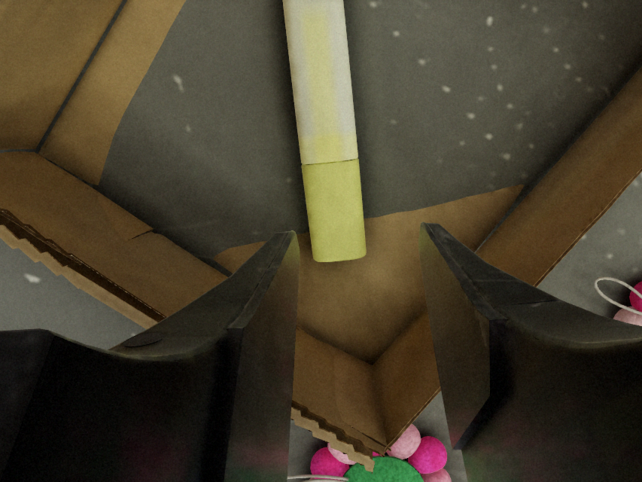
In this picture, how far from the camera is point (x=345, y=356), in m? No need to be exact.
0.24 metres

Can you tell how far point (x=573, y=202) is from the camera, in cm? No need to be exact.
19 centimetres

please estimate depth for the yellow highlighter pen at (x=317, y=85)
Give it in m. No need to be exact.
0.20 metres

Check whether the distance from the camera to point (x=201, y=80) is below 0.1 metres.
No

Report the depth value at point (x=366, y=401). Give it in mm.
214 millimetres

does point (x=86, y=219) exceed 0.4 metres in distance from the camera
No

